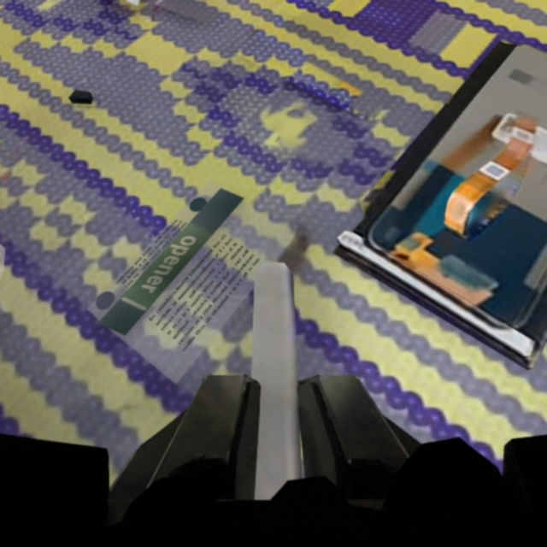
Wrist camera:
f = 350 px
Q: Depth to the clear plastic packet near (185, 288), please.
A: ~16.3 cm
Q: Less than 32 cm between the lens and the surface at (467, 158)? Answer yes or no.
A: Yes
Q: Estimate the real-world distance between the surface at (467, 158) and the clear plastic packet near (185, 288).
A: ~15.3 cm
